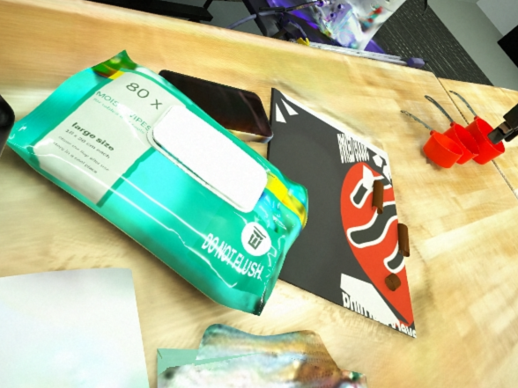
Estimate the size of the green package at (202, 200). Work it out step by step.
Real size ~ 23.1 cm
Endpoints: (54, 91), (284, 260)
Apparent size = sqrt((284 - 54)**2 + (260 - 91)**2) = 285 px
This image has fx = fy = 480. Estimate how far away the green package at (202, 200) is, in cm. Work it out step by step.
Depth = focal length * real size / apparent size = 480 * 23.1 / 285 = 38.9 cm
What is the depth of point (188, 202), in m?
0.386
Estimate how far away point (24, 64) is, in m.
0.416
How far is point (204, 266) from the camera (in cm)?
37.7
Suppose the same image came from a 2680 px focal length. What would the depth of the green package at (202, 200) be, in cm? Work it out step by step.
Depth = focal length * real size / apparent size = 2680 * 23.1 / 285 = 217.2 cm
